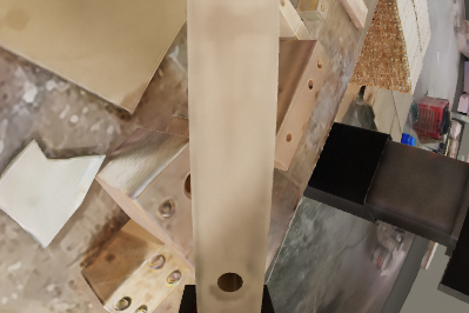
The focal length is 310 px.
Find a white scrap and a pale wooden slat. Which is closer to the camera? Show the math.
White scrap: pixel (39, 181), depth ~ 20.4 cm
Pale wooden slat: pixel (234, 212), depth ~ 7.8 cm
Comparison: 7.8 < 20.4
Closer: pale wooden slat
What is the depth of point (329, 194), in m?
0.60
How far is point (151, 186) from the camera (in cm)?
19.2
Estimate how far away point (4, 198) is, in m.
0.19
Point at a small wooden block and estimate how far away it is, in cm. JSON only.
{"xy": [133, 294], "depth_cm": 24.1}
